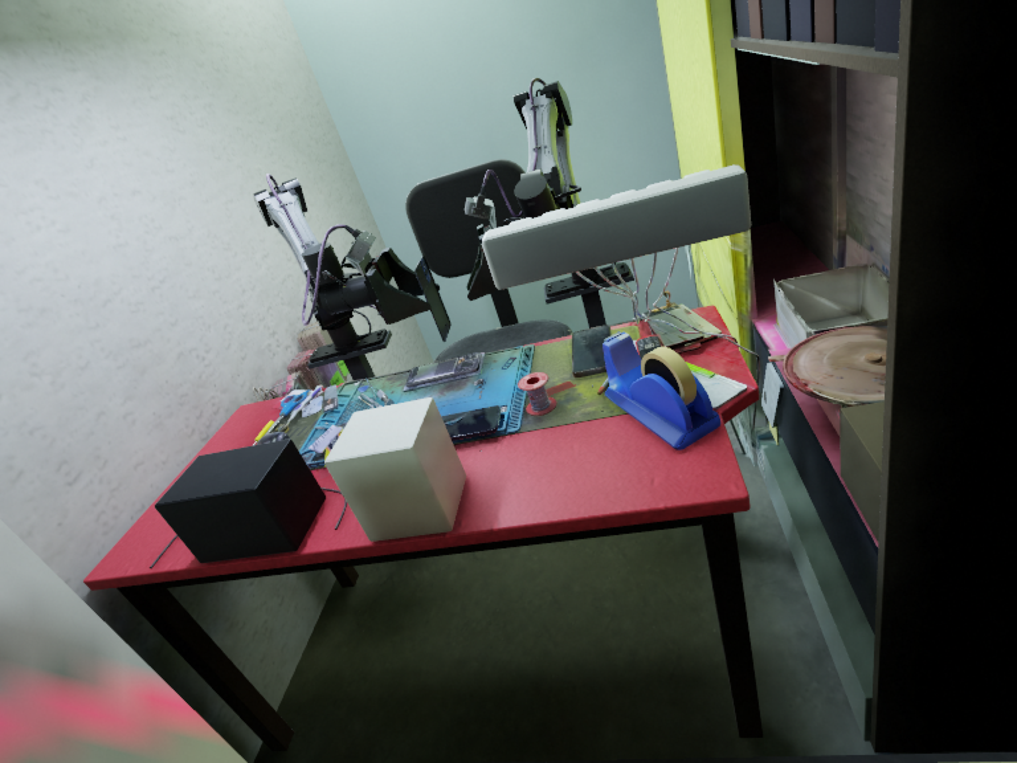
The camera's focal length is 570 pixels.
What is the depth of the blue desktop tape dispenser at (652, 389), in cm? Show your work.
Actual size ≈ 20.4 cm
Edge pixels: (603, 351), (710, 433)
Size in pixels = √((710 − 603)² + (433 − 351)²) = 135 px
Distance from the camera = focal length × actual size ÷ size in pixels = 570 × 20.4 ÷ 135 = 86.1 cm
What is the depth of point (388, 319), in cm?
103.4
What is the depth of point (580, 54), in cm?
196.4
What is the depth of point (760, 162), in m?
1.69
